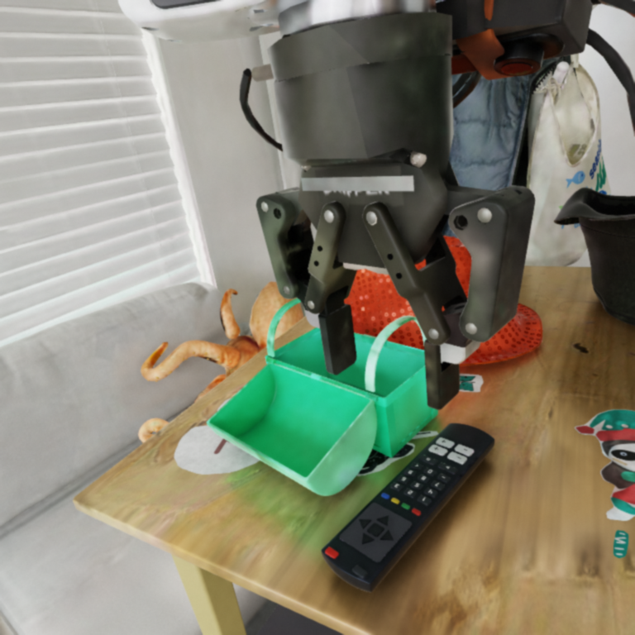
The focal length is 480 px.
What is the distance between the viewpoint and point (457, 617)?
0.251 meters

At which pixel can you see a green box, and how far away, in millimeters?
(326, 430), 388 millimeters

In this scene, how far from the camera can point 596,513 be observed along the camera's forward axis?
29.7 centimetres

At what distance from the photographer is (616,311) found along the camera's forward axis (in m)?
0.518

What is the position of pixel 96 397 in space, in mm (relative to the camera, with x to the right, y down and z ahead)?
(-569, 205, 1231)

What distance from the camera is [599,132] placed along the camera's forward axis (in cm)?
77.7

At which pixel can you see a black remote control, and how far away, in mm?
[432, 489], 309 mm

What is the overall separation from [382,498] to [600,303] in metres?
0.413

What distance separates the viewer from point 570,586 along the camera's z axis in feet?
0.843

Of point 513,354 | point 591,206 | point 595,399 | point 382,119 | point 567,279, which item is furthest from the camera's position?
point 567,279

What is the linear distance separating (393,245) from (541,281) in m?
0.528

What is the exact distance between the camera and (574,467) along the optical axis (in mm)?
335

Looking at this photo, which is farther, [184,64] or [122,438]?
[184,64]

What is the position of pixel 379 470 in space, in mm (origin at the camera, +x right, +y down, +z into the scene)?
(46, 115, 360)

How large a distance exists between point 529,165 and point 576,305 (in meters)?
0.338

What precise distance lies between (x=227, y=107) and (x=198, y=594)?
1.636 m

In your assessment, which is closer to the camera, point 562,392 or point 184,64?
point 562,392

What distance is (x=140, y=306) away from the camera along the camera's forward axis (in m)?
1.371

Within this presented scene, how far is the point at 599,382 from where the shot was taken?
0.422 metres
